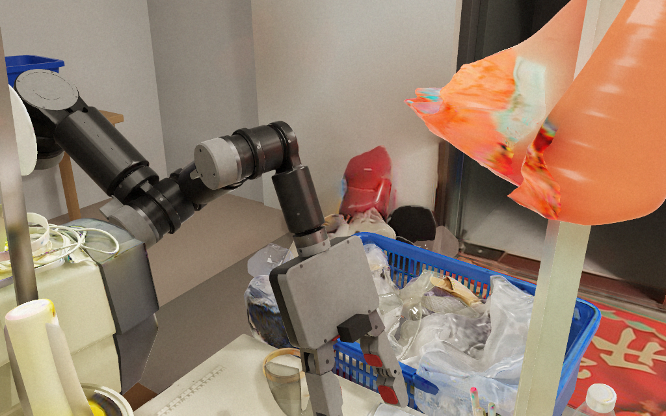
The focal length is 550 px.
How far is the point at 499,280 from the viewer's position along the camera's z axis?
1131 millimetres

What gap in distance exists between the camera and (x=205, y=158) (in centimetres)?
65.8

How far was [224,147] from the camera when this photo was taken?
2.148 ft

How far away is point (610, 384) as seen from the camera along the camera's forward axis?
6.860 ft

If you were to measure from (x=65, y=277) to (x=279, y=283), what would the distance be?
278 millimetres

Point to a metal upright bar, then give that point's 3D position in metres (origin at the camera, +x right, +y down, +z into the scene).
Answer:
(533, 395), at (0.248, 0.232, 0.681)

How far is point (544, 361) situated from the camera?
65.9cm

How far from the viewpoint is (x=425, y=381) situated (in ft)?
2.95

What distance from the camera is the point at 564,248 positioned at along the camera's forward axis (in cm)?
60.5

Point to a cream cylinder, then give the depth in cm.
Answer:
(27, 332), 39.1 cm

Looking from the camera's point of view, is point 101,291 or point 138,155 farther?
point 138,155

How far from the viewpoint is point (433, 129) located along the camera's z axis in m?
0.65

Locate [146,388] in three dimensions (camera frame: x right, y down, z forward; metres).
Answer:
(-0.478, 0.463, 1.411)

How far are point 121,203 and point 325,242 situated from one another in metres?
0.33

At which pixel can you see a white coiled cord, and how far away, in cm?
[47,265], 47.0 cm

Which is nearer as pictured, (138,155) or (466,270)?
(138,155)

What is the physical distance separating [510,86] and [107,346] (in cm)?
48.6

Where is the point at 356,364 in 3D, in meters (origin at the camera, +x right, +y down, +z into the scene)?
(0.043, 0.290, 1.021)

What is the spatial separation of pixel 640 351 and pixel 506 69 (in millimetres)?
2147

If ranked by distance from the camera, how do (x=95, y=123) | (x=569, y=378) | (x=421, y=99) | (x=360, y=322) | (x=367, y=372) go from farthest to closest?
(x=367, y=372) → (x=569, y=378) → (x=95, y=123) → (x=360, y=322) → (x=421, y=99)
